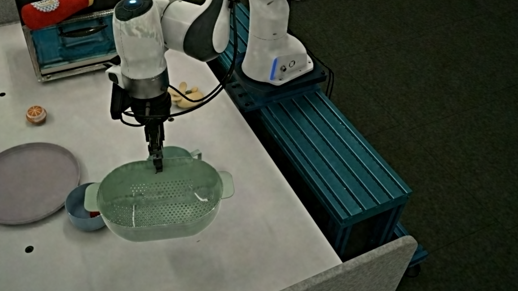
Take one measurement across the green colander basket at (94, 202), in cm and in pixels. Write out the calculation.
Actual size: about 30.9 cm
Opposite edges: (84, 207), (234, 192)
Size in pixels = sqrt((234 - 84)^2 + (207 - 192)^2) = 151 px
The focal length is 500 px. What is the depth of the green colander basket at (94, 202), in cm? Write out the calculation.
Distance = focal length * actual size / size in pixels = 500 * 30.9 / 151 = 102.3 cm
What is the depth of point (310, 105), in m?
1.608
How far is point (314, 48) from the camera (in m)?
2.833
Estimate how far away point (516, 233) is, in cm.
196.9
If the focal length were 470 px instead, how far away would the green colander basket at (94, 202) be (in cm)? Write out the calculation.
Distance = focal length * actual size / size in pixels = 470 * 30.9 / 151 = 96.2 cm
